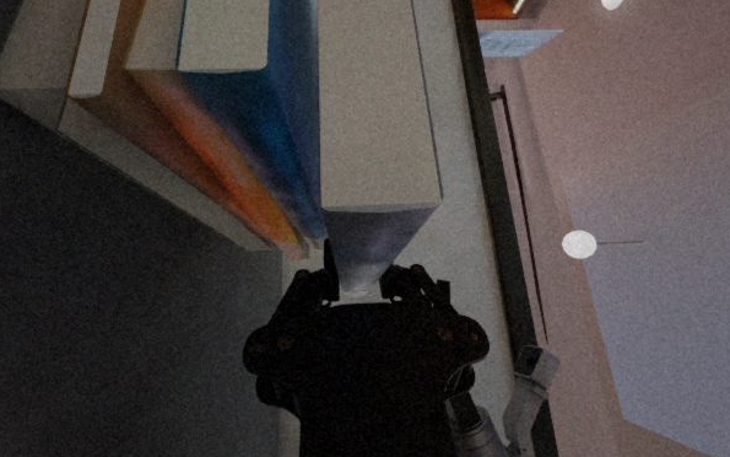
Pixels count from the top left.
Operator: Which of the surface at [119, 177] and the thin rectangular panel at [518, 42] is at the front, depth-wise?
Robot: The surface at [119, 177], by the look of it.
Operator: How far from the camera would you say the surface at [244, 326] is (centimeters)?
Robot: 31.0 centimeters from the camera.
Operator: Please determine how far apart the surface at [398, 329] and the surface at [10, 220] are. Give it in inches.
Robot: Close to 5.6 inches.
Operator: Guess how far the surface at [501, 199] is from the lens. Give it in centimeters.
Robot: 54.6 centimeters, roughly.
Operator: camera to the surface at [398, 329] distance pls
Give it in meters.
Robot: It's about 0.110 meters away.
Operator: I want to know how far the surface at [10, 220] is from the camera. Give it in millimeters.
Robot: Roughly 94 millimeters.
